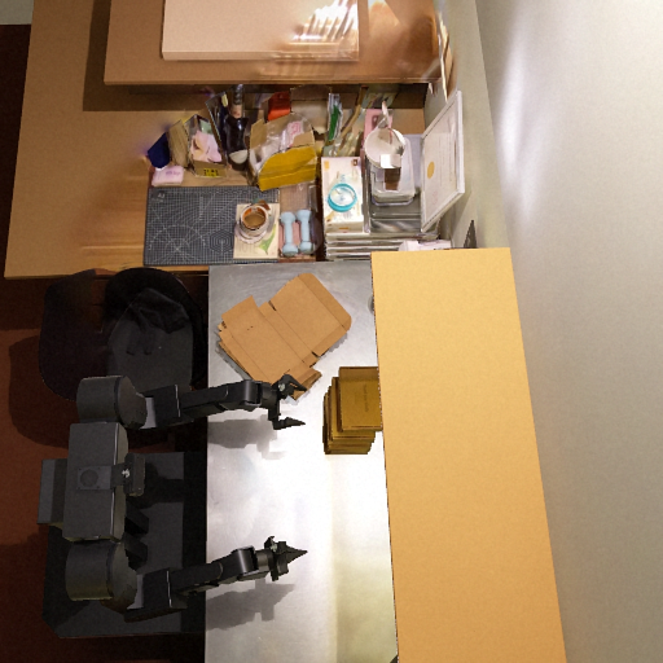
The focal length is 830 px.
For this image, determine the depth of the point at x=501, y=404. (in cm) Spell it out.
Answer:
one hundred seventy-two centimetres
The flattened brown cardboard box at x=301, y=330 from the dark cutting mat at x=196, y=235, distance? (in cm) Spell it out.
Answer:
fifty-four centimetres
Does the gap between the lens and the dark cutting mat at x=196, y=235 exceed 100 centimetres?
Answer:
yes
